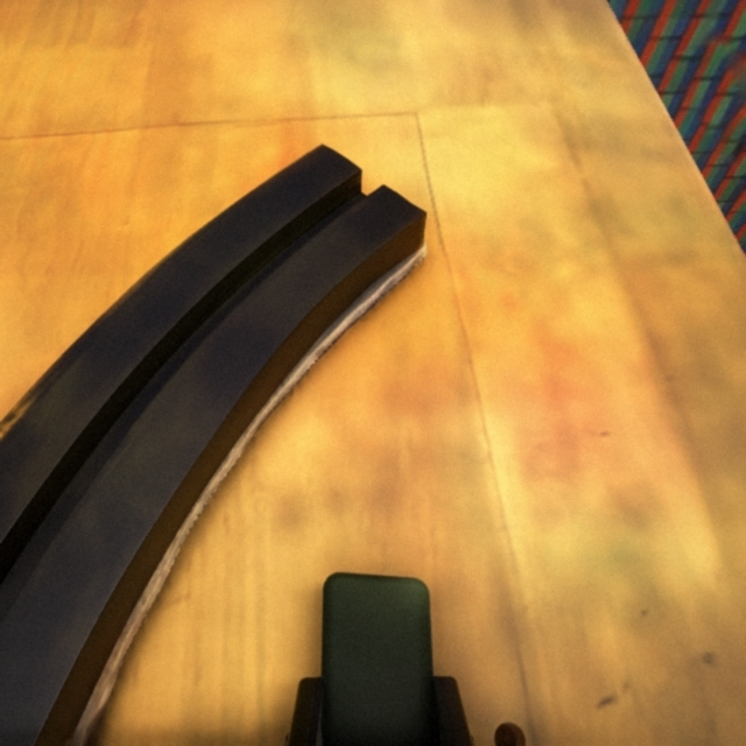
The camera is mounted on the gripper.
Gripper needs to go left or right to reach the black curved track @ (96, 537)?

Left for the black curved track @ (96, 537).

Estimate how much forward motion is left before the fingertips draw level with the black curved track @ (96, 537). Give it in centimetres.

1.9 cm along the approach axis.

